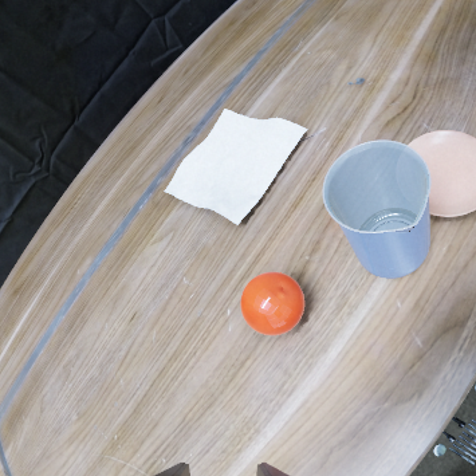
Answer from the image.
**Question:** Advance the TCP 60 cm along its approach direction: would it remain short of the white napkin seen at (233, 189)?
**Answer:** No

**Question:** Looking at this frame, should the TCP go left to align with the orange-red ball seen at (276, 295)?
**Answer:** No

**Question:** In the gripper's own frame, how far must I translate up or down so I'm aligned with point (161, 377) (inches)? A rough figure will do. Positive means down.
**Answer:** +6

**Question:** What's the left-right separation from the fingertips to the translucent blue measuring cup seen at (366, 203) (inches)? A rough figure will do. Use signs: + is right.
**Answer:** +5

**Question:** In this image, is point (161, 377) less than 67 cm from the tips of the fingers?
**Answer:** Yes

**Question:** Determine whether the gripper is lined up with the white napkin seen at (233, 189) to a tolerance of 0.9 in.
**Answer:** No

